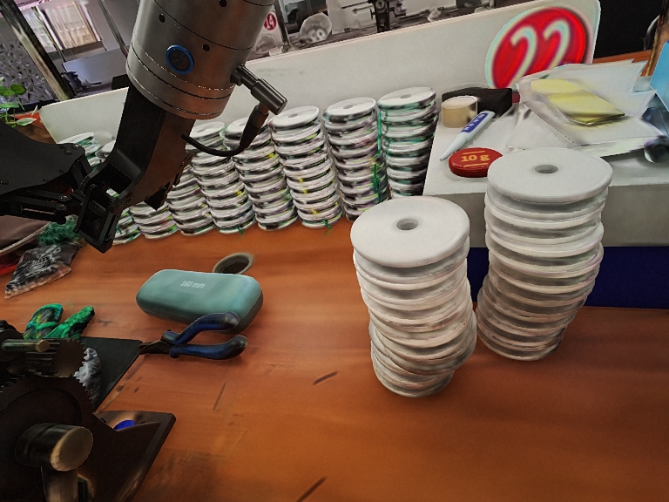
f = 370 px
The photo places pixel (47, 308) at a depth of 47.2 centimeters.
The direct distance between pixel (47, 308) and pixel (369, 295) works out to 46.8 centimeters.
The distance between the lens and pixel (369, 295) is 22.0 centimeters.
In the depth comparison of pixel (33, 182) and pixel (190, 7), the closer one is pixel (190, 7).
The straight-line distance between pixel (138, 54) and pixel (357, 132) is 28.1 centimeters.
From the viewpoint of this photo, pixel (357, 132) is 43.6 centimeters away.
